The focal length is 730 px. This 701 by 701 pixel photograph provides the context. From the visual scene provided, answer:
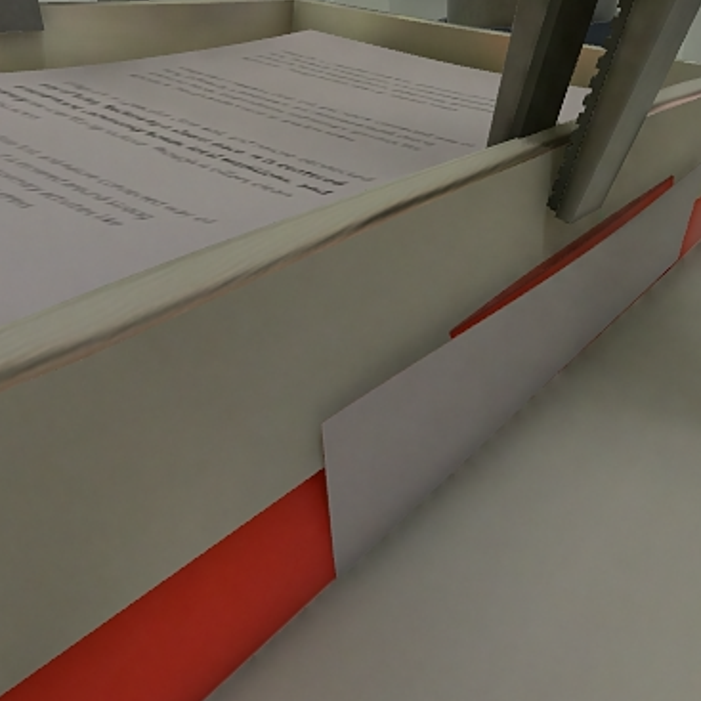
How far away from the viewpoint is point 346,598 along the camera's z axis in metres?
0.154

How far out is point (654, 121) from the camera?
0.222m

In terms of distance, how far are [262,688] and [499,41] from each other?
0.323 meters

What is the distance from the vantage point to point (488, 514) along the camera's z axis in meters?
0.172

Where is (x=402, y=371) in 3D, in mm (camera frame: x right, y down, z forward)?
(11, 5, 146)

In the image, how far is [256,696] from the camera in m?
0.135

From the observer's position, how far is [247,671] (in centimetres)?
14.0

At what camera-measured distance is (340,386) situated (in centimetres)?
13.6

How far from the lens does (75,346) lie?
0.299 feet

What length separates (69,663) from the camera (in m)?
0.109

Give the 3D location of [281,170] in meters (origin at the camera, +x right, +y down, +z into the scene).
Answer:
(-0.019, -0.052, 0.219)

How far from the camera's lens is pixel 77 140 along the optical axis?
9.17 inches

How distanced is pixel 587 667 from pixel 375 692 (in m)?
0.041

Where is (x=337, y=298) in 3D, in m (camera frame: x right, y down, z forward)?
(-0.002, -0.009, 0.128)
